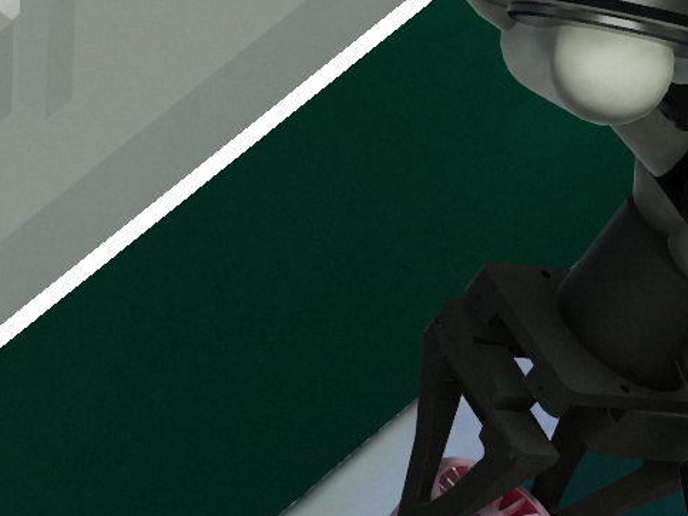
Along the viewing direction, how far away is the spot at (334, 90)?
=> Around 2.39 metres.
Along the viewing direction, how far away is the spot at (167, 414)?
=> Around 2.28 metres.
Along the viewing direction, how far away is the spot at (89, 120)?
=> Around 1.20 metres.
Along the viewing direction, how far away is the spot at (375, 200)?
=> Around 2.35 metres.
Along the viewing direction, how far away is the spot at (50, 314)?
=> Around 2.31 metres.
